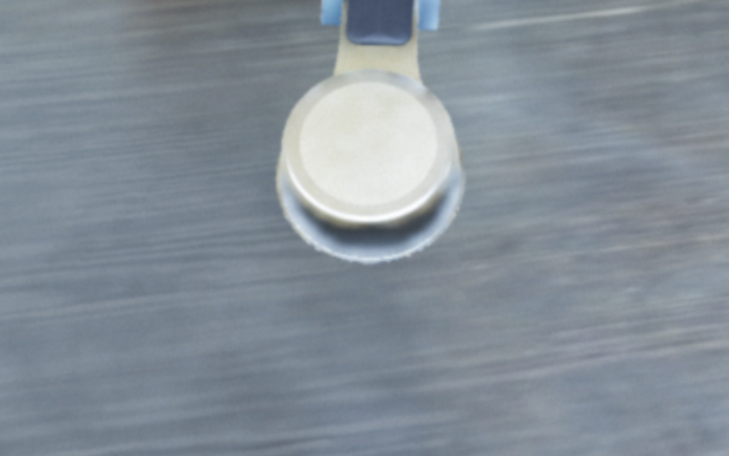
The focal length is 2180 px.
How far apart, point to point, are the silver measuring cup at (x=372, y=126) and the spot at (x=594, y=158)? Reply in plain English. Best guess: 134 millimeters.
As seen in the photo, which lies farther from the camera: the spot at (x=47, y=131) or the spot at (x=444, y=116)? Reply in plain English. Farther: the spot at (x=47, y=131)
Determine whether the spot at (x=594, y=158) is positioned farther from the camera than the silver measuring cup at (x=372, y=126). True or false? True
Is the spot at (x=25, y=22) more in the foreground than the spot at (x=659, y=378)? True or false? False
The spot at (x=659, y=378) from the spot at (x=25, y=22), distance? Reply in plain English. My estimate is 298 millimeters.
